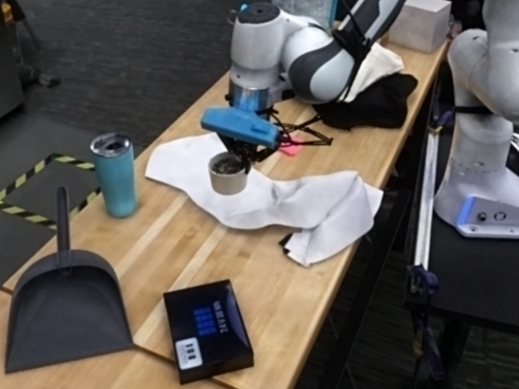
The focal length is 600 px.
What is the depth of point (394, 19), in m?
1.061
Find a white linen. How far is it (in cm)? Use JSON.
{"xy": [326, 217], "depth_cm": 129.3}
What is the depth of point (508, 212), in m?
1.243
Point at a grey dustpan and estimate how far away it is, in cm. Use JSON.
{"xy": [82, 308], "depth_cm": 113.8}
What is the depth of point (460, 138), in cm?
120.7
